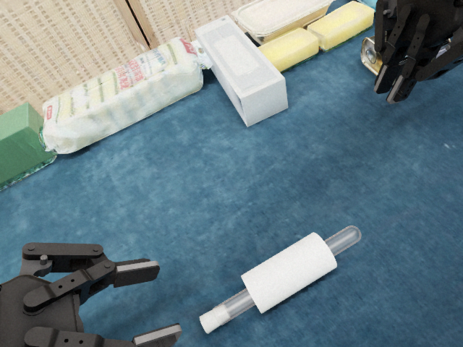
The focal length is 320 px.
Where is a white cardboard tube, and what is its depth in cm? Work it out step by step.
Pixel: (270, 278)
Opposite edges: (250, 295), (328, 247)
Apparent span = sqrt((328 - 250)^2 + (295 - 247)^2) = 92 px
Actual span ≈ 9.7 cm
Depth = focal length * actual span / apparent span = 320 * 9.7 / 92 = 33.7 cm
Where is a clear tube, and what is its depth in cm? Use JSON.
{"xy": [228, 314], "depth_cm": 34.8}
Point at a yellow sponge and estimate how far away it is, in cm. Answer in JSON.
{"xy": [328, 37], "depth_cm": 57.7}
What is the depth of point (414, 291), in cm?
33.8
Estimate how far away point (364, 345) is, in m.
0.321
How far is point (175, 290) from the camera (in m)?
0.404
